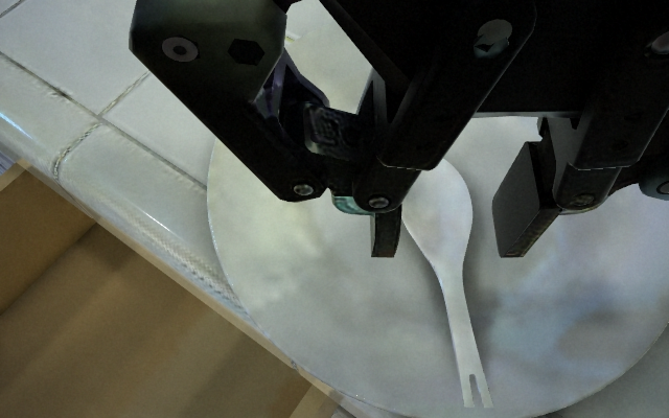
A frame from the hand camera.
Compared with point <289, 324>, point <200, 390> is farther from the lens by 196 mm.
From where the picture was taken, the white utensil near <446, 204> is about 236 mm away.
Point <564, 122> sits 109 mm from the camera.
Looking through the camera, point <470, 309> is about 214 mm away.
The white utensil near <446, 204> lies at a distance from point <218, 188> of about 104 mm.
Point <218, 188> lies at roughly 226 mm from the camera.
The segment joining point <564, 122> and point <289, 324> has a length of 128 mm.
